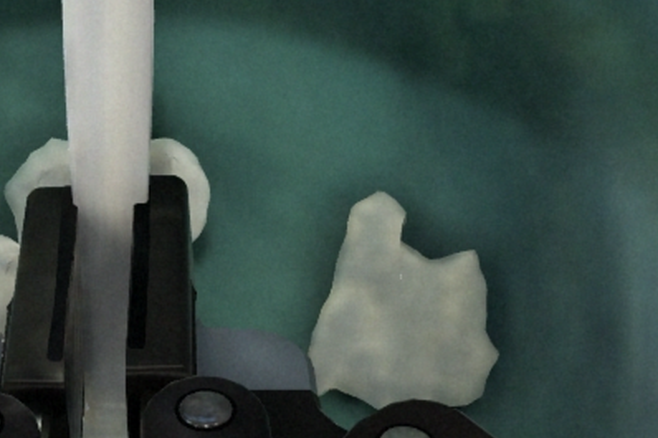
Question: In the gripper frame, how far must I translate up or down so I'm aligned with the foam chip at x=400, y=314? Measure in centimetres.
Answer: down 2.7

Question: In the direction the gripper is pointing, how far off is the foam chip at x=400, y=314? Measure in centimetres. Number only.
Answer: 2.0

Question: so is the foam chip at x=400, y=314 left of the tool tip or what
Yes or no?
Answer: no

